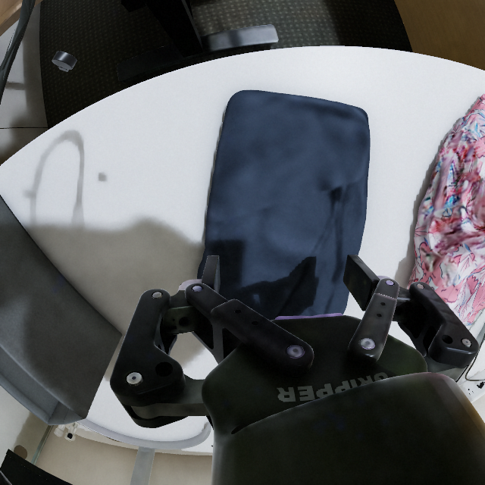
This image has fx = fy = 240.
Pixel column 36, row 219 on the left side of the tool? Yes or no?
yes

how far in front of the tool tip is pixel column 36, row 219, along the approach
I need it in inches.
2.5 in

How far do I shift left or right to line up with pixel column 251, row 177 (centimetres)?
left: 2.1 cm

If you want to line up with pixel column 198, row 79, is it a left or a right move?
left

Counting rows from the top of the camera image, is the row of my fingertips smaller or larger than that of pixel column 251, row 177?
larger

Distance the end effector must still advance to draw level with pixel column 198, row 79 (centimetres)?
6.2 cm

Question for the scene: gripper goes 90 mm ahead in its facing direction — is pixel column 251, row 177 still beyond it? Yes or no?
no

